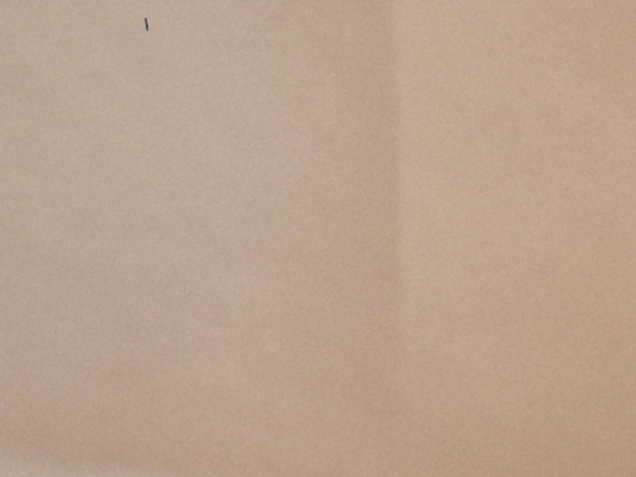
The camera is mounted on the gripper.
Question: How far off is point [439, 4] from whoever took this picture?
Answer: About 374 millimeters.

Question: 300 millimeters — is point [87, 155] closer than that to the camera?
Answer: no

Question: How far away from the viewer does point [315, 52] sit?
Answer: Somewhere near 393 millimeters.

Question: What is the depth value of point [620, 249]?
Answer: I'd say 399 millimeters.

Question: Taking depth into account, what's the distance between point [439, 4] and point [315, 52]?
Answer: ~46 millimeters

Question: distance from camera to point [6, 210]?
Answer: Somewhere near 460 millimeters.

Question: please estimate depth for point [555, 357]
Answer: It's about 428 millimeters away.

